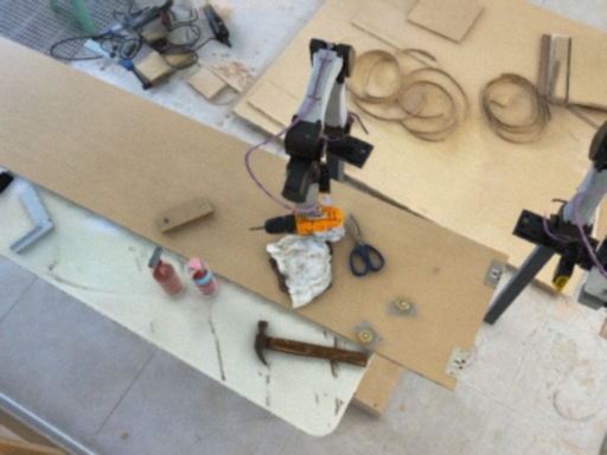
is the large wooden panel located at 91,145 further away than 0.75 m from cam
A: No
B: Yes
B
Which would the camera see as farther away: point 160,7 or the table located at 71,258?
A: the table located at 71,258
B: point 160,7
B
How much distance separates the camera from the white rag located at 310,269?
A: 1.59 m
B: 3.27 m
C: 6.72 m
A
How far apart are the large wooden panel located at 91,145 and the table located at 71,258 in real space, point to point?
A: 0.23 m
B: 0.36 m
C: 0.56 m
B
When you look at this picture and think about how far things are from the camera, which would you say is nearer, point 505,398 or point 394,10?
A: point 394,10
B: point 505,398
B
Find the real distance, not the image one, between the white rag located at 310,269 and point 545,224.
A: 0.63 m
B: 0.44 m
A
Quick one: depth of point 590,125?
A: 1.51 m
B: 2.59 m
B
